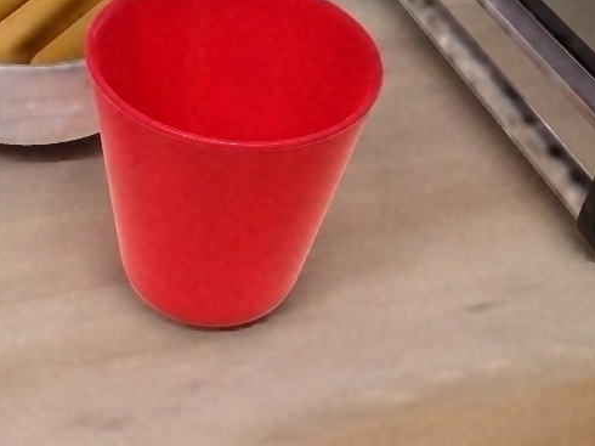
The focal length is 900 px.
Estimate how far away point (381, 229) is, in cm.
30.6
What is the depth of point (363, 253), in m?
0.297
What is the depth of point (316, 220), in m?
0.244
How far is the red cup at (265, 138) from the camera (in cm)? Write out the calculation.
True size ≈ 6.8 cm
Edges: (105, 168), (365, 121)
Size in pixels = √((365 − 105)² + (168 − 121)²) = 264 px
Depth = focal length × true size ÷ size in pixels = 900 × 6.8 ÷ 264 = 23.2 cm
